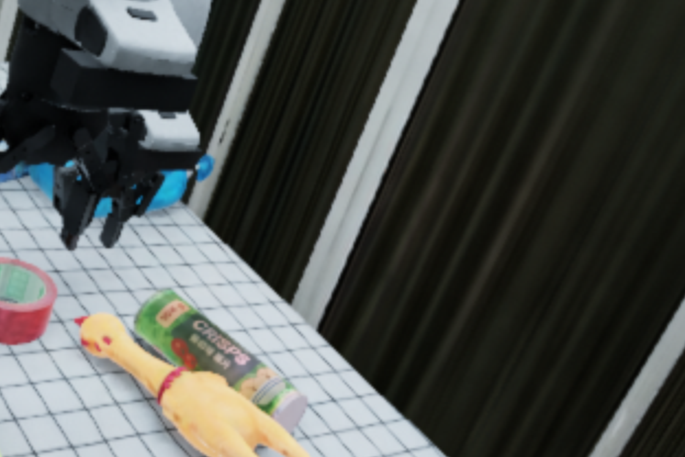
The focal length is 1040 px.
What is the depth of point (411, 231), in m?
1.531
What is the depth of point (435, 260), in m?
1.544
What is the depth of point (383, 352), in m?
1.612
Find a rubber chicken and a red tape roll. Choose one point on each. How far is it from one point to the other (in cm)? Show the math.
Rubber chicken: at (218, 431), depth ≈ 101.5 cm
Red tape roll: at (38, 310), depth ≈ 110.7 cm
Offset in the image plane ≈ 22.3 cm
Depth offset = 110.7 - 101.5 = 9.2 cm
Straight-line distance = sqrt(offset in the image plane^2 + depth offset^2) = sqrt(22.3^2 + 9.2^2) = 24.1 cm
